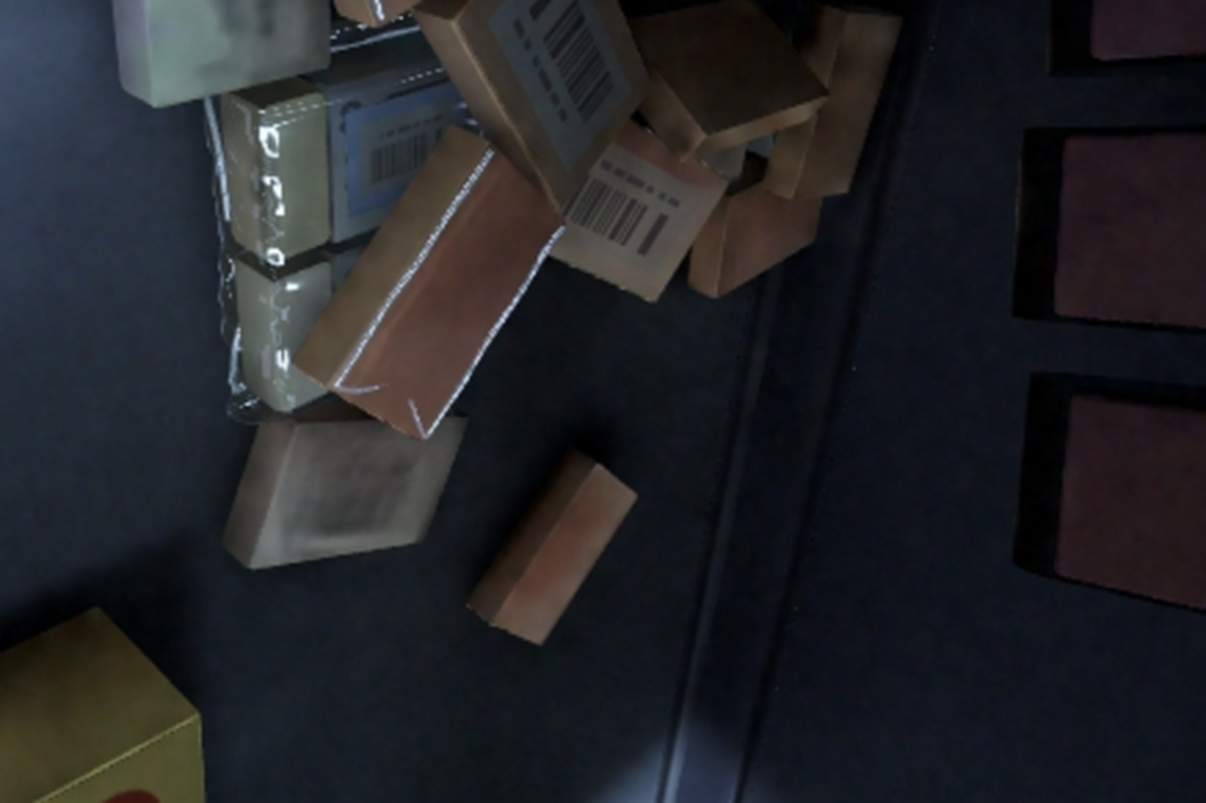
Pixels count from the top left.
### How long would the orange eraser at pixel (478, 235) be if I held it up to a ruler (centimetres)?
approximately 4.2 cm

